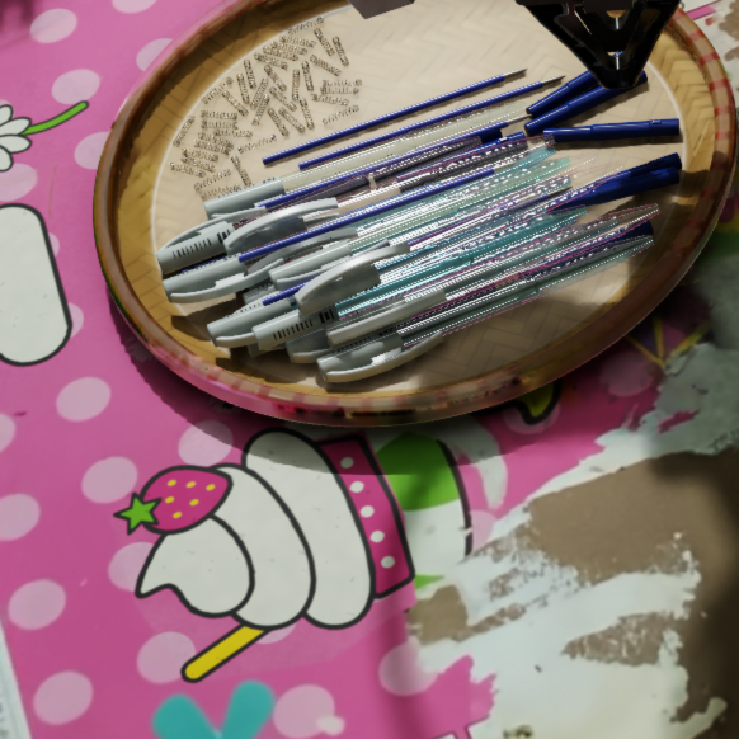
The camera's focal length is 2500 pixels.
What depth does the camera see the point at 230,287 at? (in centimetres) Answer: 101.0
Depth estimate for the point at 348,566, please. (in centimetres) Answer: 93.7
What's the length of the vector from the point at 219,700 to the white capped clear pen barrel located at 311,300? (in centimetres) Answer: 16.6
Please give distance of the point at 635,180 from the point at 348,566. (in centimetres) Answer: 20.4
